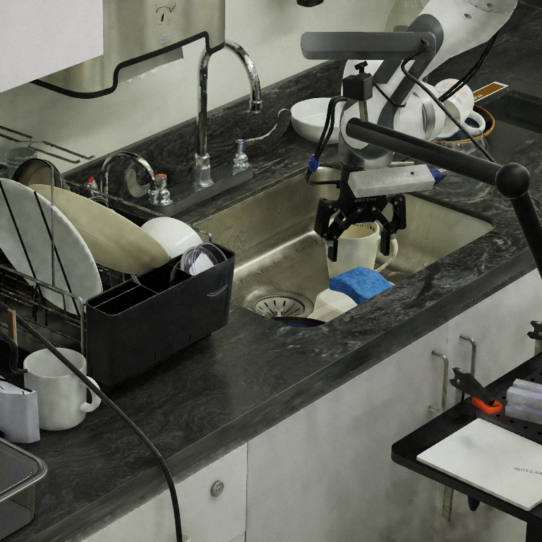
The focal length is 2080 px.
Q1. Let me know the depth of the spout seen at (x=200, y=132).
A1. 351 cm

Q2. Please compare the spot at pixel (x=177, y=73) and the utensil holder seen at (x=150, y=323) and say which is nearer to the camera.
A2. the utensil holder seen at (x=150, y=323)

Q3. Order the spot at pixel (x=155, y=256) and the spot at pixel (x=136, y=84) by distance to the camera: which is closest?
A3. the spot at pixel (x=155, y=256)

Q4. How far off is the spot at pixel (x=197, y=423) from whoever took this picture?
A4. 288 cm

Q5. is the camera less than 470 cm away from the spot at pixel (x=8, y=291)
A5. yep

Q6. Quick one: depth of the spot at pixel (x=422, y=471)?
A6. 303 cm

